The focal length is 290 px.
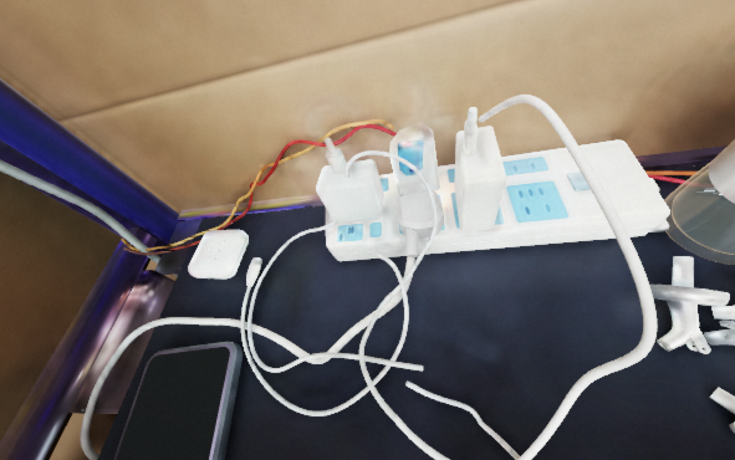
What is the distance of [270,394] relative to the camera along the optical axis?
201 millimetres

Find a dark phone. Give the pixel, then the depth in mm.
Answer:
[197,403], 198 mm

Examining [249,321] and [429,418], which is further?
[249,321]

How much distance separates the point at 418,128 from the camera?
7.40 inches

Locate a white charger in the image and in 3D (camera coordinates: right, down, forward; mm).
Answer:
(474, 210), at (68, -12, 179)

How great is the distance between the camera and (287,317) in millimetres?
231

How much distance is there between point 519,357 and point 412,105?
187 mm

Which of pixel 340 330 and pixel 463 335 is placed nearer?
pixel 463 335

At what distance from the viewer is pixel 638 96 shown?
7.66 inches

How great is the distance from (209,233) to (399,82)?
0.216 metres

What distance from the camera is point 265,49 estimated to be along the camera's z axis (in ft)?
0.604

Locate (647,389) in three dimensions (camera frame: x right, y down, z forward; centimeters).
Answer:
(15.8, 9.0, 15.6)

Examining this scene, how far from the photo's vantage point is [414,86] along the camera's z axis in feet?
0.651

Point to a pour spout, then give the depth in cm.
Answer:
(679,335), 15.8 cm

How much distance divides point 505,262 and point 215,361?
0.746 feet

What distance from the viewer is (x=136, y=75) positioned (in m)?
0.204

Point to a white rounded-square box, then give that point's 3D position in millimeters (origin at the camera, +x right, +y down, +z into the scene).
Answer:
(212, 255), at (-138, 23, 258)

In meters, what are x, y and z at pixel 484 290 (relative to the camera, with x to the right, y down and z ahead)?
(0.086, 0.044, 0.207)

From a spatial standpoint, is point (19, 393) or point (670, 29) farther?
point (19, 393)

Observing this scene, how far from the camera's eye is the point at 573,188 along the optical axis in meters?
0.198

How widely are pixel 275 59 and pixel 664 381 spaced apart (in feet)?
0.993
